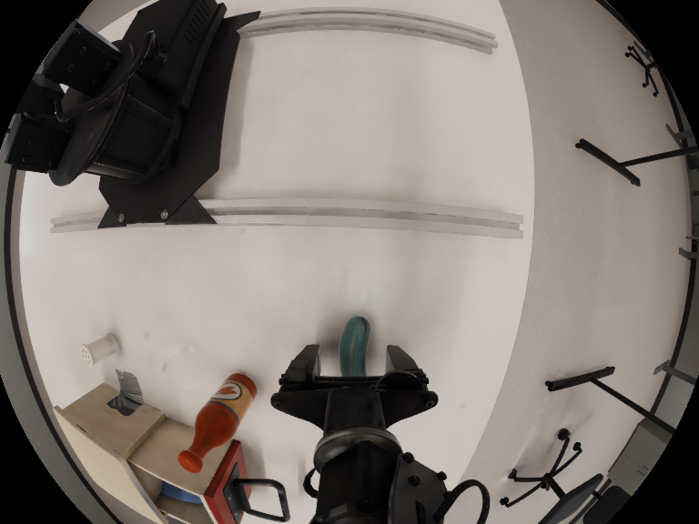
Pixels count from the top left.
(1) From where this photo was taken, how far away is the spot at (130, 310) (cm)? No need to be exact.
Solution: Estimated at 20cm.
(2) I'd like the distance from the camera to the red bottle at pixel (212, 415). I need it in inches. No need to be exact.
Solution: That's 6in.
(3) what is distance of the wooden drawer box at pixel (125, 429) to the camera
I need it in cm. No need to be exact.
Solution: 16cm, roughly.
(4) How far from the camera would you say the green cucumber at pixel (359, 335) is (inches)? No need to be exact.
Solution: Around 7in.
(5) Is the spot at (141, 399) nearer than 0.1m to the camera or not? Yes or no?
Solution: no
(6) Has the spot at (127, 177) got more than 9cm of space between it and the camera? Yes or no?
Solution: yes
